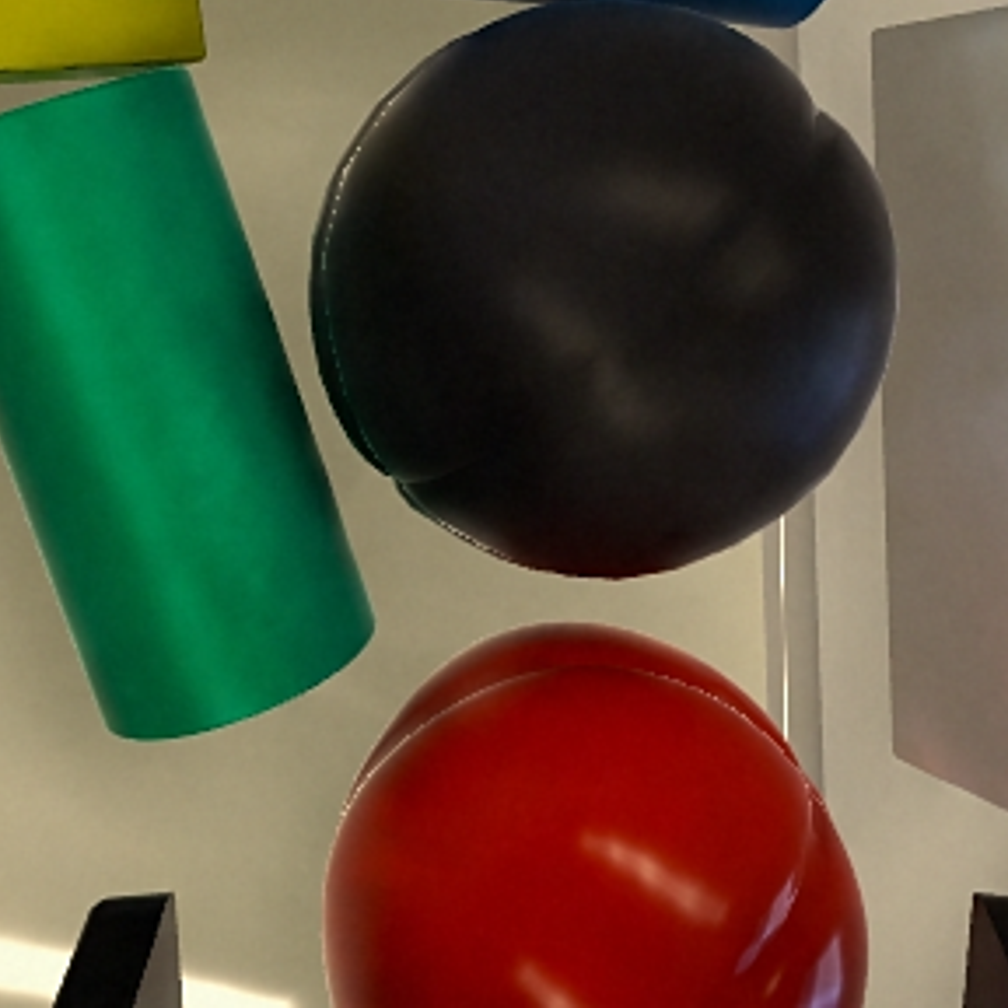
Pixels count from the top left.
The black ball at (554,211) is approximately 5.3 centimeters in width.
The real width of the green cylinder at (222,516) is roughly 2.8 centimeters.
Judging from the image, the green cylinder at (222,516) is about 6.0 centimeters long.
